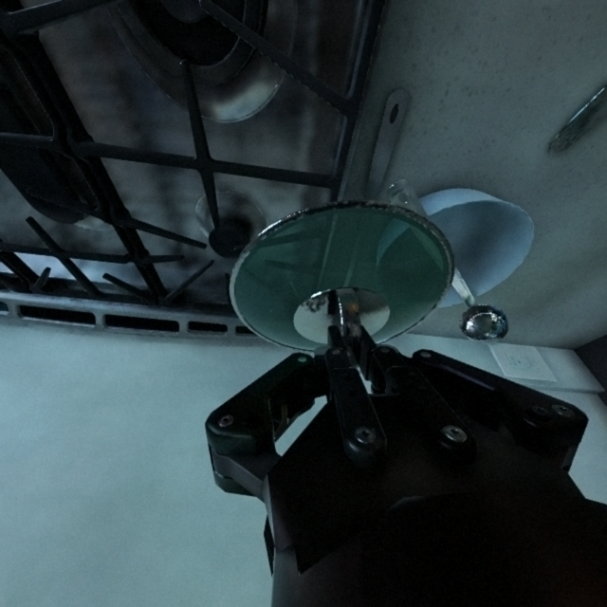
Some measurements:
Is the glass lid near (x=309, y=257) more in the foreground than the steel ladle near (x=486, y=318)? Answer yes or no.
yes
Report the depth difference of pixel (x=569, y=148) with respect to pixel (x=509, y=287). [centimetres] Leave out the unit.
-16.4
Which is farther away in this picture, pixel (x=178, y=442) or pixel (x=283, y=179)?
pixel (x=178, y=442)
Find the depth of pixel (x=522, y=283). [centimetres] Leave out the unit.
40.5
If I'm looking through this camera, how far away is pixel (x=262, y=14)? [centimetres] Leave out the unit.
19.5
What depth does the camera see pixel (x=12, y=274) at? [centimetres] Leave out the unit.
41.7
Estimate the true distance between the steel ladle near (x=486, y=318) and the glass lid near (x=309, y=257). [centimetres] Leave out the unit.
35.1
